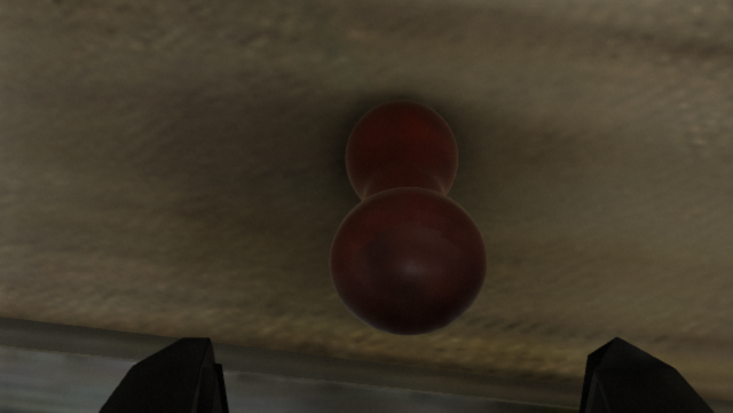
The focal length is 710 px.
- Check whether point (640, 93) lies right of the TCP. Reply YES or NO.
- YES
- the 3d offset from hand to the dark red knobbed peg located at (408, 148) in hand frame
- Right: 0.003 meters / up: 0.013 meters / forward: 0.054 meters
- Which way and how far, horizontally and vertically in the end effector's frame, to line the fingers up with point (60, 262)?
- Left: 0.085 meters / down: 0.030 meters
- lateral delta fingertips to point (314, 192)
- Left: 0.018 meters
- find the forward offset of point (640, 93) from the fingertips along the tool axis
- 0.074 meters
